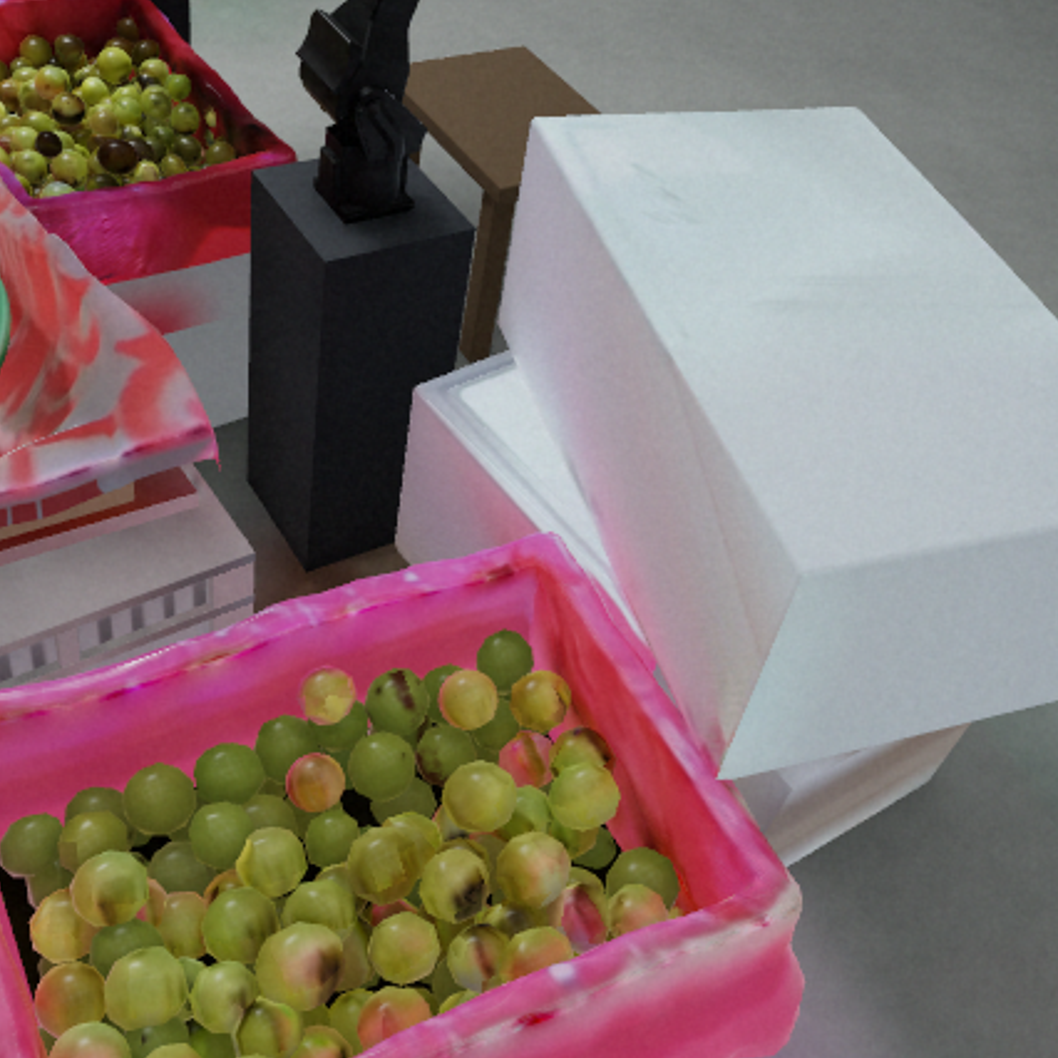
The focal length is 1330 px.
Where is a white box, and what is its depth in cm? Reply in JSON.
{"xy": [751, 281], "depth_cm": 79.3}
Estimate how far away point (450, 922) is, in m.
0.741
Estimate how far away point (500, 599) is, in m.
0.862
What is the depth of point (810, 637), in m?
0.676
